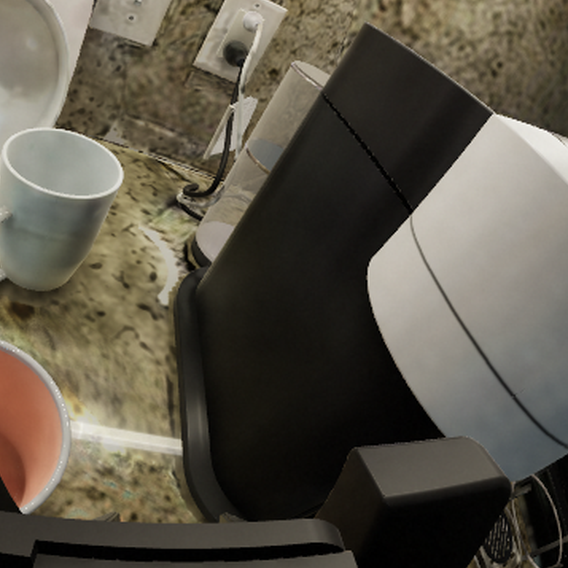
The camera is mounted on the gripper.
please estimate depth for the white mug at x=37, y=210 26.2 cm
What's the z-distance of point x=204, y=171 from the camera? 62.2 cm
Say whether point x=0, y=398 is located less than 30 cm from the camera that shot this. Yes
